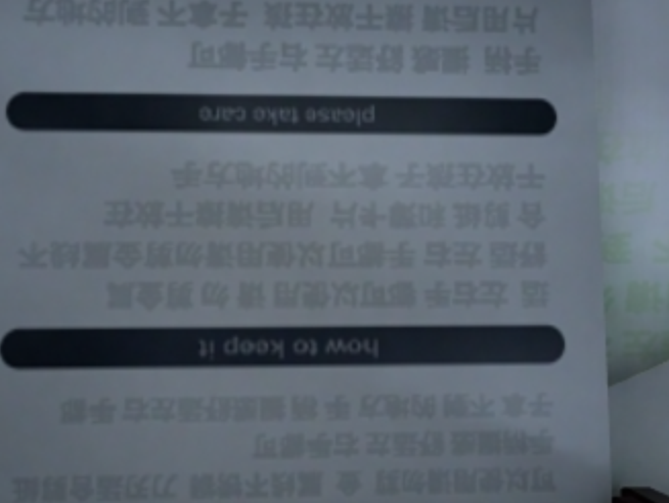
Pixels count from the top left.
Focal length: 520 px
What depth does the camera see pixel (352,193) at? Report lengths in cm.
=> 7.2
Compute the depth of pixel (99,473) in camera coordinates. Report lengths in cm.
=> 6.4
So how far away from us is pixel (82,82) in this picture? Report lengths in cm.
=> 6.7
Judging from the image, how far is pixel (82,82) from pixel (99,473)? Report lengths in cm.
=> 5.2
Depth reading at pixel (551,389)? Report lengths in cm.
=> 7.5
